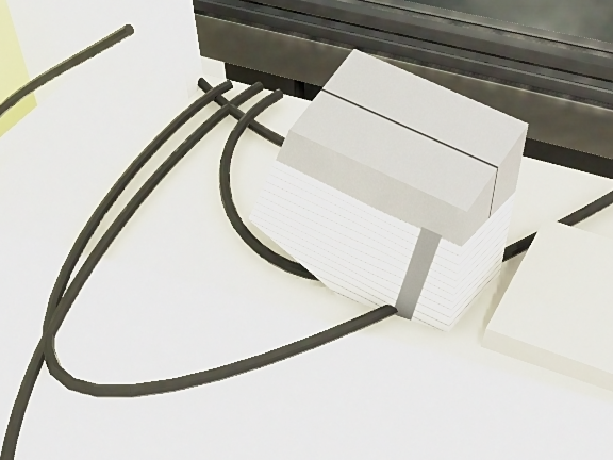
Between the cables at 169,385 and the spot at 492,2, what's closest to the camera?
the cables at 169,385

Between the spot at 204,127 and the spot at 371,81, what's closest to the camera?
the spot at 371,81

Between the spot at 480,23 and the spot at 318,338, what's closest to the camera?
the spot at 318,338

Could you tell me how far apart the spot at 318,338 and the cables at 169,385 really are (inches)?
approximately 2.3 inches

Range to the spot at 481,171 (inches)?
approximately 12.5 inches

